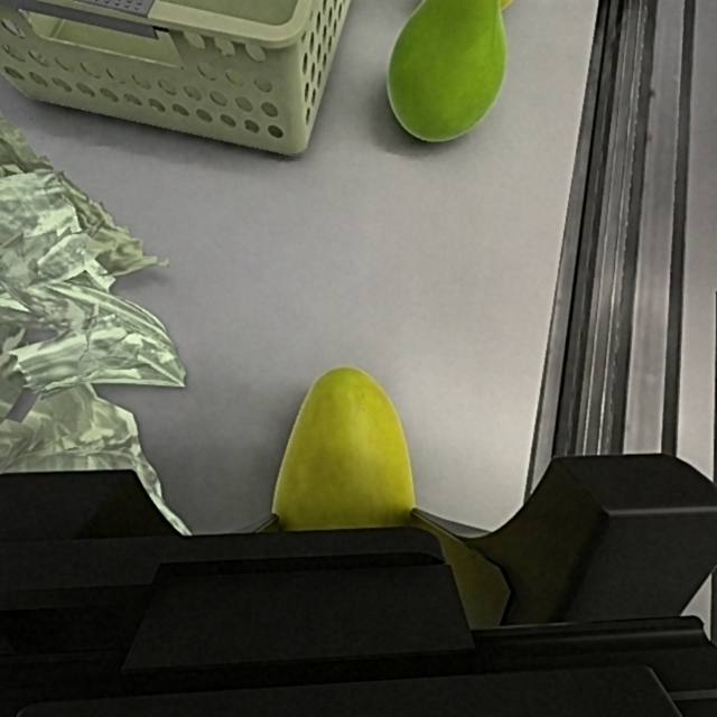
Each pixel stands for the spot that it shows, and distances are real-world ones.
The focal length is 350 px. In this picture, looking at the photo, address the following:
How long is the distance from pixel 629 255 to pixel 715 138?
11.4 cm

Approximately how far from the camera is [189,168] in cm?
23.0

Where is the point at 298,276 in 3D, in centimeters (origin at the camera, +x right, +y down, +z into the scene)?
(-3.7, -5.1, 21.7)

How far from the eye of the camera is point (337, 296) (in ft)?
0.706

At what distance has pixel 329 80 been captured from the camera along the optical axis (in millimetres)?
252

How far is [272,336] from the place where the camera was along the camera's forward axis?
20.8 cm

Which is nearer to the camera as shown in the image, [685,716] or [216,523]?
[685,716]

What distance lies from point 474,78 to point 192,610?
0.254m

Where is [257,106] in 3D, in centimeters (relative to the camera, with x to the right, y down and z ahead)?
(-5.7, -14.2, 19.6)

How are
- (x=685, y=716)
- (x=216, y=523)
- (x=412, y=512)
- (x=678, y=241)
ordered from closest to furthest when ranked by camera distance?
(x=685, y=716) < (x=412, y=512) < (x=216, y=523) < (x=678, y=241)

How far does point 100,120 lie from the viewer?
23.5 centimetres

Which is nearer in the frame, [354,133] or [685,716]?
[685,716]

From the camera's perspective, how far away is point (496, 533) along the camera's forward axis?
0.068 meters

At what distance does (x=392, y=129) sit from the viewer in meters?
0.245

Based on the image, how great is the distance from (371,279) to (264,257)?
2.69 inches

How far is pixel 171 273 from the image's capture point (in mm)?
213

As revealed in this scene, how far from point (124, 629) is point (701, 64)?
0.437 meters
